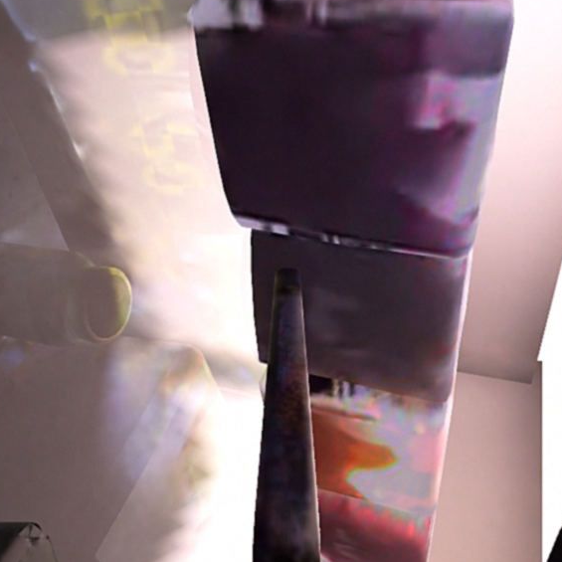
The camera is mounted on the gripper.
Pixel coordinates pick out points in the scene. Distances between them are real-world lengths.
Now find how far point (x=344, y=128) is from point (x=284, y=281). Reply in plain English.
That's roughly 93 mm.
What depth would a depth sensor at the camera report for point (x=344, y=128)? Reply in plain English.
It's roughly 254 mm from the lens.
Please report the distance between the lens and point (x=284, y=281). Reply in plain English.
About 204 mm.
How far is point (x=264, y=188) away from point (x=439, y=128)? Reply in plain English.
Approximately 101 mm.
